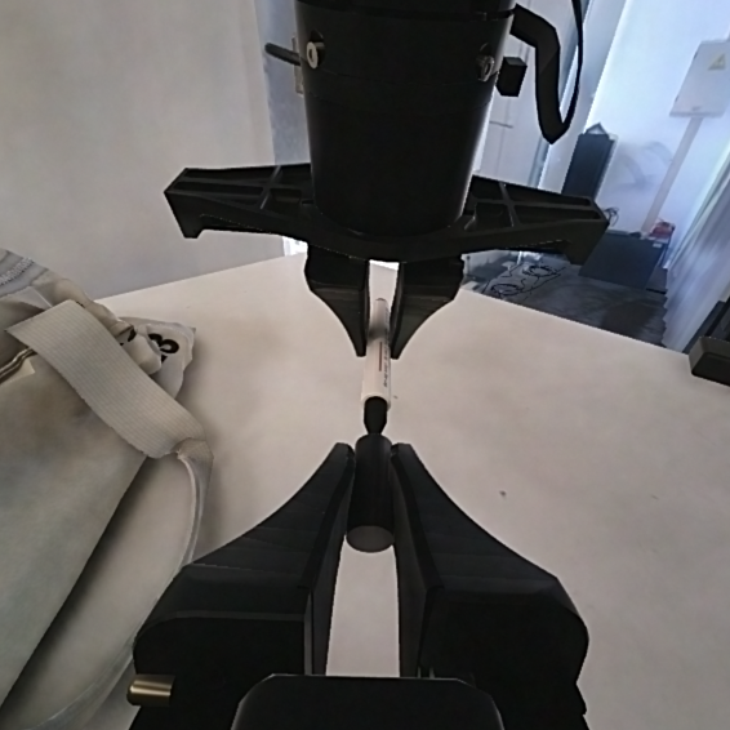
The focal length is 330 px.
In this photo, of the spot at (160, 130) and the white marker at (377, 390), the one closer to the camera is the white marker at (377, 390).
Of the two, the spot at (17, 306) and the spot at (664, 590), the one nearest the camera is the spot at (664, 590).
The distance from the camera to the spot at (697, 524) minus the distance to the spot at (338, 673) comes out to 6 centimetres.
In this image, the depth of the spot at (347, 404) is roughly 31 centimetres.
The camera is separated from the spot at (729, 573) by 19 centimetres.
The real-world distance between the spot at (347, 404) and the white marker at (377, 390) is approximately 17 centimetres.
